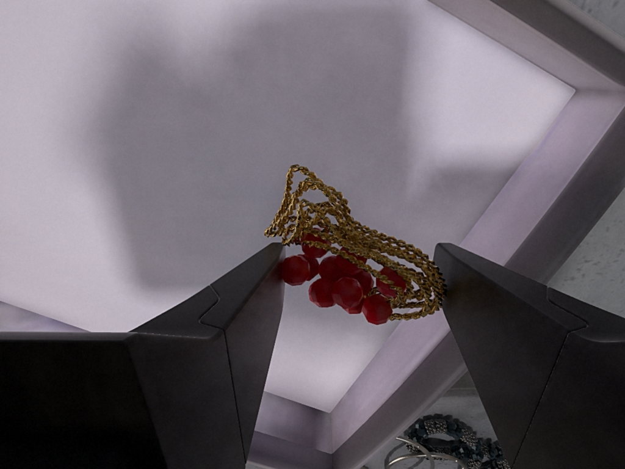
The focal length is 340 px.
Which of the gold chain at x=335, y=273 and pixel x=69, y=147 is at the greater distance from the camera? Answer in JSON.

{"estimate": "pixel x=69, y=147"}

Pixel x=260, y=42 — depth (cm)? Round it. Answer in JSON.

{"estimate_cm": 11}

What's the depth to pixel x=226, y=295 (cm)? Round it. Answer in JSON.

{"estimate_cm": 7}

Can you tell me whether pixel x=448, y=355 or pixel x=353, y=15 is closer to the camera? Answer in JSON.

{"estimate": "pixel x=353, y=15"}

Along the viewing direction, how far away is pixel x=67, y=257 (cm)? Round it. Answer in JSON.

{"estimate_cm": 15}

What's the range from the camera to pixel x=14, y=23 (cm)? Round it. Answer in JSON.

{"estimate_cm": 11}

